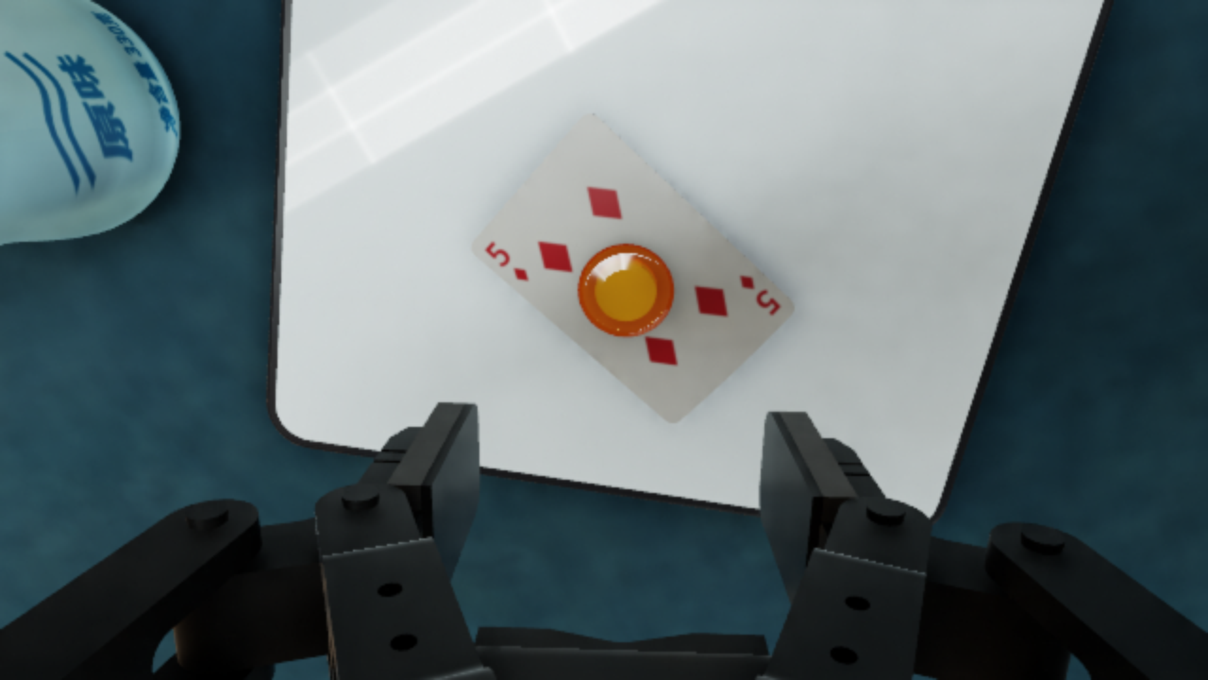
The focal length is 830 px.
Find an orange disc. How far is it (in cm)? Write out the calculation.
Location: (627, 284)
Edge pixels: (577, 289), (673, 289)
Size in the image = 673 - 577 = 96 px
Real size ≈ 2.8 cm
Depth = focal length * real size / size in the image = 830 * 2.8 / 96 = 24.2 cm
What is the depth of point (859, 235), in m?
0.25
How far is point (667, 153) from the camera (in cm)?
24.6
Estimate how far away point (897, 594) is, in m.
0.09
